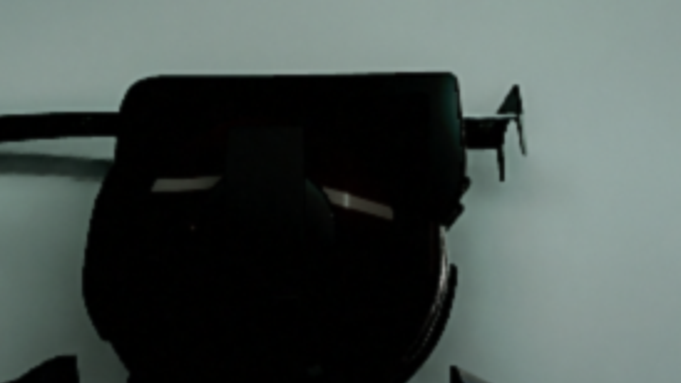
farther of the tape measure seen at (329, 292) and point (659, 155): point (659, 155)
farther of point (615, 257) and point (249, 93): point (615, 257)
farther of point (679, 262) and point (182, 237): point (679, 262)
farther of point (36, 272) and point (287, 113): point (36, 272)
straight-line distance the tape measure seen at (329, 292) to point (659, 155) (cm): 11.9
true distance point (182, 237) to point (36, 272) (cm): 6.8
